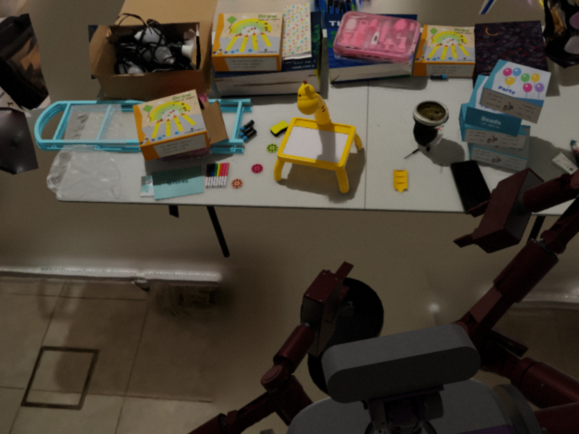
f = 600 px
How much distance separates the camera from the yellow drawing board seen at (308,148), in cm? Reply in plain English.
=> The yellow drawing board seen at (308,148) sits 162cm from the camera.
How much distance separates the camera from the light blue plastic rack seen at (60,141), in cm? Reply in plain English.
=> The light blue plastic rack seen at (60,141) sits 183cm from the camera.
How much distance separates the camera from the blue box seen at (502,140), in cm? Reply in plain English.
=> The blue box seen at (502,140) sits 159cm from the camera.
